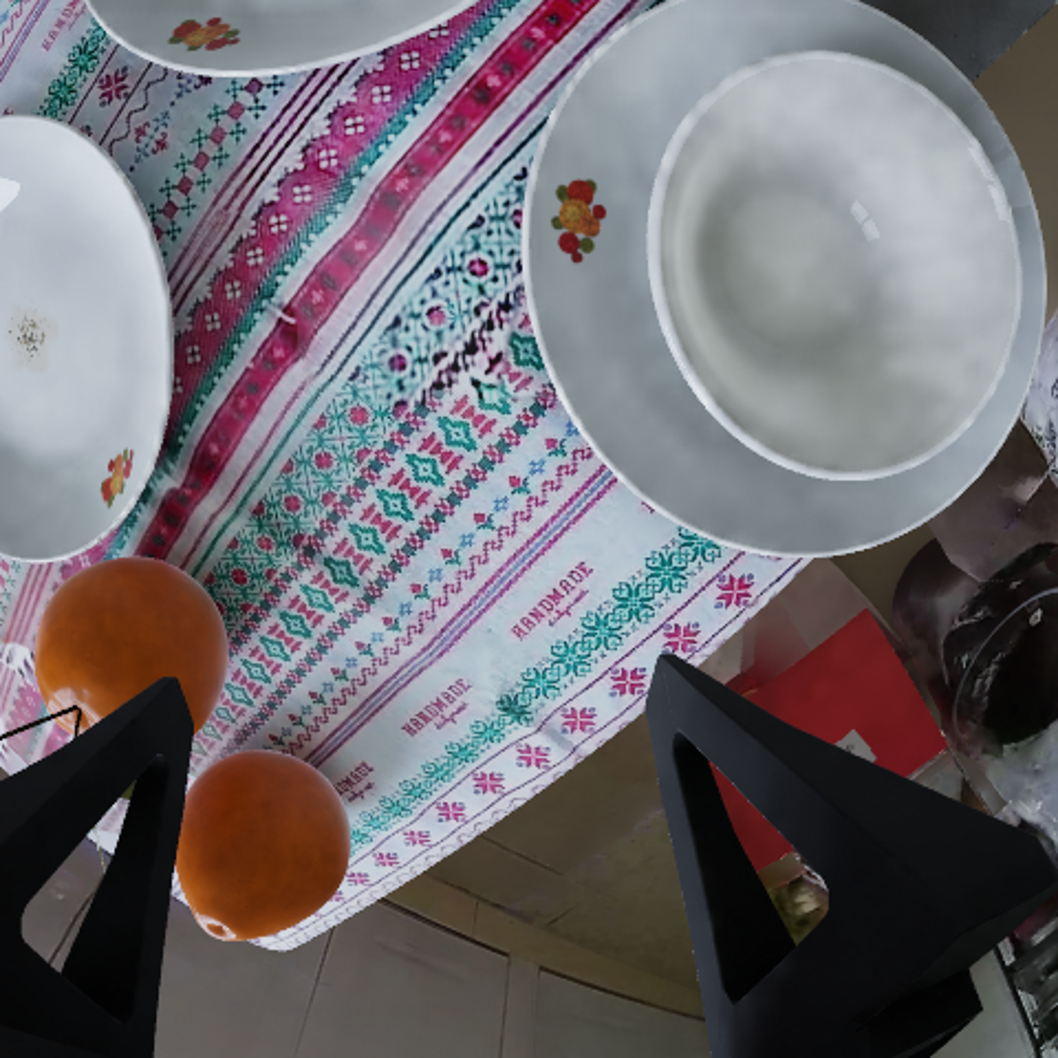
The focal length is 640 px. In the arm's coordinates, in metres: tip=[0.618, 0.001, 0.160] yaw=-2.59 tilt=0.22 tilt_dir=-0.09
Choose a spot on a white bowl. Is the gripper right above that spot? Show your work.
White bowl: at (825, 217)
Where the gripper would land: (477, 488)
Gap right in the picture ≈ 0.110 m
Gap up in the picture ≈ 0.101 m
Picture right, in the arm's axes = (cos(yaw), sin(yaw)) = (cos(-2.59), sin(-2.59)) = (-0.852, -0.524)
Picture up, in the arm's axes = (-sin(yaw), cos(yaw)) = (0.524, -0.852)
Move = gap right × picture right + gap up × picture up = 0.110 × (-0.852, -0.524) + 0.101 × (0.524, -0.852) = (-0.041, -0.144) m
Goal = tip + move = (0.618, 0.001) + (-0.041, -0.144) = (0.577, -0.143) m
Distance to move = √((-0.041)² + (-0.144)²) = 0.150 m
Lined up (within 0.02 m)? 0.150 ≥ 0.02, so no
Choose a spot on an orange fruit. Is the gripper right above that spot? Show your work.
Orange fruit: at (267, 827)
Where the gripper would land: (477, 488)
Gap right in the picture ≈ -0.075 m
Gap up in the picture ≈ -0.124 m
Picture right, in the arm's axes = (cos(yaw), sin(yaw)) = (cos(-2.59), sin(-2.59)) = (-0.852, -0.524)
Picture up, in the arm's axes = (-sin(yaw), cos(yaw)) = (0.524, -0.852)
Move = gap right × picture right + gap up × picture up = -0.075 × (-0.852, -0.524) + (-0.124) × (0.524, -0.852) = (-0.001, 0.145) m
Goal = tip + move = (0.618, 0.001) + (-0.001, 0.145) = (0.617, 0.146) m
Distance to move = √((-0.001)² + 0.145²) = 0.145 m
Lined up (within 0.02 m)? 0.145 ≥ 0.02, so no
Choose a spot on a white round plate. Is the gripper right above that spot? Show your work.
White round plate: at (1, 373)
Where the gripper would land: (477, 488)
Gap right in the picture ≈ -0.204 m
Gap up in the picture ≈ 0.049 m
Picture right, in the arm's axes = (cos(yaw), sin(yaw)) = (cos(-2.59), sin(-2.59)) = (-0.852, -0.524)
Picture up, in the arm's axes = (-sin(yaw), cos(yaw)) = (0.524, -0.852)
Move = gap right × picture right + gap up × picture up = -0.204 × (-0.852, -0.524) + 0.049 × (0.524, -0.852) = (0.199, 0.065) m
Goal = tip + move = (0.618, 0.001) + (0.199, 0.065) = (0.817, 0.066) m
Distance to move = √(0.199² + 0.065²) = 0.209 m
Lined up (within 0.02 m)? 0.209 ≥ 0.02, so no
